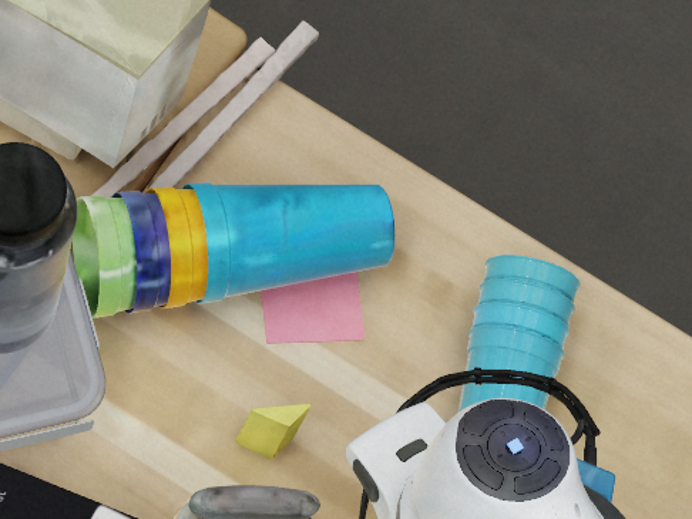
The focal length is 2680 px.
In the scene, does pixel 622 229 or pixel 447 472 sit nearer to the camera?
pixel 447 472

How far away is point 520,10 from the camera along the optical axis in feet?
10.94

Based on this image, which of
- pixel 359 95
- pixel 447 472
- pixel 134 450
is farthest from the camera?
pixel 359 95

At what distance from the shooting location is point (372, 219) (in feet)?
6.67

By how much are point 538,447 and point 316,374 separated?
0.49 meters

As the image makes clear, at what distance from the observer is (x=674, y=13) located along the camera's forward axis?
132.97 inches

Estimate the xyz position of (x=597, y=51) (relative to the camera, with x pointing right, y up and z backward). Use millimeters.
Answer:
(312, 258, -3334)

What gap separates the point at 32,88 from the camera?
2005 mm

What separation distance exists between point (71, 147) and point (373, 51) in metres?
1.25

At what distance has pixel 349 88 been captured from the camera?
3.25m

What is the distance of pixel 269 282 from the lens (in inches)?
79.59

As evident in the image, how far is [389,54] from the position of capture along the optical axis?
3.27 meters

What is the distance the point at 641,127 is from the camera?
10.847ft

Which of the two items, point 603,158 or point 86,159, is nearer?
point 86,159

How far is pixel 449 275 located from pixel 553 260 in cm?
8.7

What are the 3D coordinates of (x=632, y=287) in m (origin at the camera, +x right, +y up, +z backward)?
(0.344, -0.034, -3.220)

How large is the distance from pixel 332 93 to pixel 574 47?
31.9 cm
